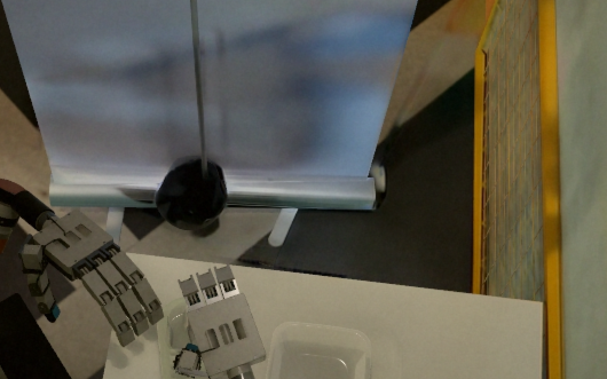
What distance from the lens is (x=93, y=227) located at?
214.5 cm

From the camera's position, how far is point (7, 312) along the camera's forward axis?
2.594 meters

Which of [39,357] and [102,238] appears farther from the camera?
[39,357]

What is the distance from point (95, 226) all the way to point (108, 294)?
0.142 metres

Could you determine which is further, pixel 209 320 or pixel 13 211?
pixel 13 211

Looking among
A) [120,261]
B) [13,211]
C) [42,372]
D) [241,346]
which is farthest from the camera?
[42,372]

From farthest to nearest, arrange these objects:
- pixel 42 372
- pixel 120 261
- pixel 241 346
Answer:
pixel 42 372
pixel 120 261
pixel 241 346

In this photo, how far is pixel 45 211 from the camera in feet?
7.153

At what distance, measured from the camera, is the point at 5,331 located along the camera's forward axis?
2.575 meters

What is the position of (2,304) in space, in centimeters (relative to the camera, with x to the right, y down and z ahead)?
(-65.6, 25.0, 260.2)

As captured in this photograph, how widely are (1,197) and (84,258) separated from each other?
24.6 centimetres

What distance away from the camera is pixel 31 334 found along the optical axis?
257.5cm

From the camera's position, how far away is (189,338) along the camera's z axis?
85.65 inches

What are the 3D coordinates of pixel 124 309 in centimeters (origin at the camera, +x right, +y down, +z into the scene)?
(-31.3, 21.0, 208.5)

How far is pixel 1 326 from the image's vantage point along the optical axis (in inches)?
101.54

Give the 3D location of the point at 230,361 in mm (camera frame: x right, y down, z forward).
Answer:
(-118, 279, 1939)

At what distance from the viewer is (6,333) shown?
2.573 m

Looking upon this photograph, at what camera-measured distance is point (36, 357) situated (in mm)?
2554

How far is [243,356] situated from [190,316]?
0.360 feet

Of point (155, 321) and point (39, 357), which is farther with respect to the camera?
point (39, 357)

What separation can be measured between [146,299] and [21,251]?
0.236 metres

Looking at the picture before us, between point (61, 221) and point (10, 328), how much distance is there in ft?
1.711

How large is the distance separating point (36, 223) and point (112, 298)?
23.2 cm
